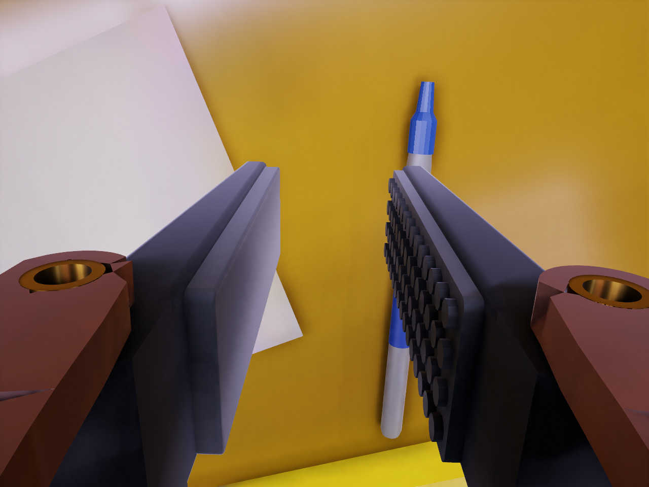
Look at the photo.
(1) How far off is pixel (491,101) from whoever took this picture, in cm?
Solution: Approx. 17.6 centimetres
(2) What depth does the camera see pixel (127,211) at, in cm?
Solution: Approx. 18.7 centimetres
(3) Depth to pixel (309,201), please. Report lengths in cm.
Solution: Approx. 18.7 centimetres
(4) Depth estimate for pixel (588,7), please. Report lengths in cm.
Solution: Approx. 16.7 centimetres
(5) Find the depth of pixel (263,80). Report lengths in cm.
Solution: Approx. 17.5 centimetres
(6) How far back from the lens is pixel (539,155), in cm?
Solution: Approx. 18.1 centimetres
